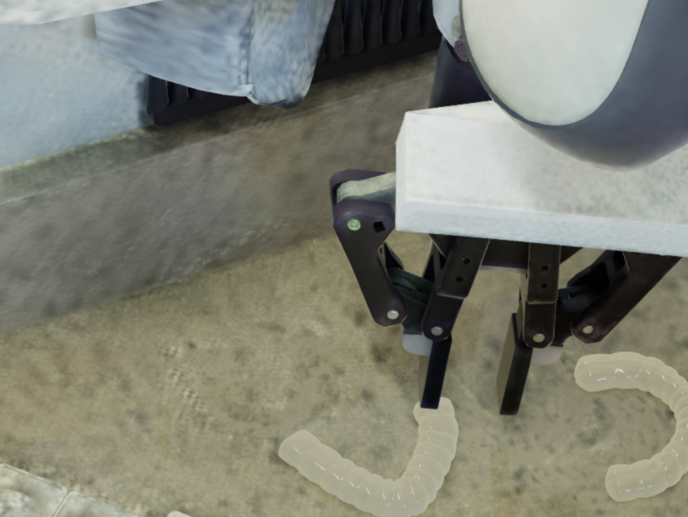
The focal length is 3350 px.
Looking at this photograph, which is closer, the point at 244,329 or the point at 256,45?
the point at 256,45

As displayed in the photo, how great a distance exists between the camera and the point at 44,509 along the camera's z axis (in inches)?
51.54

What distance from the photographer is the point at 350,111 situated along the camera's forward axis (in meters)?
1.36

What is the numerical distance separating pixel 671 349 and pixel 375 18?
0.18 meters

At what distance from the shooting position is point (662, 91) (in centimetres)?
101.2

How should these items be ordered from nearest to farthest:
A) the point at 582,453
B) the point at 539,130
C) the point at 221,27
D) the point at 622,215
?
the point at 539,130 < the point at 622,215 < the point at 221,27 < the point at 582,453

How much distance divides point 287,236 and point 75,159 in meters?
0.11

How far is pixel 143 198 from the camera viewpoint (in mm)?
1350

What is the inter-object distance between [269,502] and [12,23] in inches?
8.73

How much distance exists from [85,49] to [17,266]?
10.0 cm

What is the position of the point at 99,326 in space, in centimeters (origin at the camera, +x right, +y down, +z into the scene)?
(-10.1, 2.8, 137.6)

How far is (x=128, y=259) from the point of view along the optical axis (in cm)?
137.2

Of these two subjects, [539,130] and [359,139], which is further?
[359,139]

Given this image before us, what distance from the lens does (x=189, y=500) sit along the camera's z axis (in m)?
1.32

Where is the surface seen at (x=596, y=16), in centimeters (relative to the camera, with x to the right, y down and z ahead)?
(7.6, -7.3, 100.5)

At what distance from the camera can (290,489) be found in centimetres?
132.1

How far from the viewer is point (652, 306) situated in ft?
4.56
